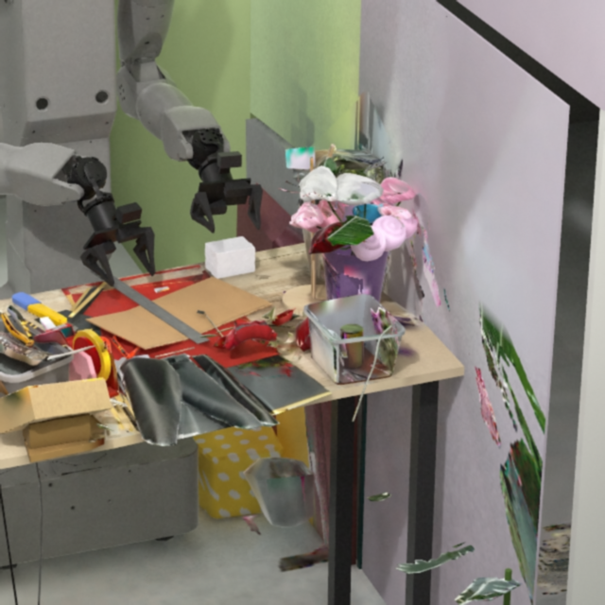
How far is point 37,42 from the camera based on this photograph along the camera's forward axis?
14.982 feet

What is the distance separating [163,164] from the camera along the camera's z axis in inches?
238.66

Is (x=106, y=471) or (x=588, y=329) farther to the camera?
(x=106, y=471)

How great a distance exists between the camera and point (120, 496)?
5.000 metres

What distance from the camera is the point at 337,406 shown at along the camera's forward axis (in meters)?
4.682

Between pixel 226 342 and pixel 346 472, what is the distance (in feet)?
1.943

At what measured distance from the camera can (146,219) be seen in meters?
6.294

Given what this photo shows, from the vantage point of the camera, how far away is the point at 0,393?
4.044 m

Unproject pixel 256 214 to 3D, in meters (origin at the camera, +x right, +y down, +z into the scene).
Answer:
(-0.088, -0.169, 4.549)

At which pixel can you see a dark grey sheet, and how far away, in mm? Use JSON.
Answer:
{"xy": [263, 374], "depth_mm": 4251}

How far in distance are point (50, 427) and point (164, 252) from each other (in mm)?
2233

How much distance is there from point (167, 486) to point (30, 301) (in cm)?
71.6

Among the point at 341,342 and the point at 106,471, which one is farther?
the point at 106,471

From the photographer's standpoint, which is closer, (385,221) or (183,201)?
(385,221)

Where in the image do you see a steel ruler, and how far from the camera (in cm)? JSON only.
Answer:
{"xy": [167, 318], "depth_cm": 444.2}

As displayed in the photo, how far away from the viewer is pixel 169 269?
4.647m

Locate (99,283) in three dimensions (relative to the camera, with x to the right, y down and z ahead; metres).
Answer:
(-0.391, -0.037, 4.589)

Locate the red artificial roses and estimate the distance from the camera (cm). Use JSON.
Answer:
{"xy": [257, 330], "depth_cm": 426.5}

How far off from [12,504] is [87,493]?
0.524 feet

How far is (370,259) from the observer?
14.001ft

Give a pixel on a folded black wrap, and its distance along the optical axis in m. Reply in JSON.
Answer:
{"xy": [162, 388], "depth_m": 4.146}

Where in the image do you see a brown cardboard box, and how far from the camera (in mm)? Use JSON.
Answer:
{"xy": [41, 409], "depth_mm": 3930}
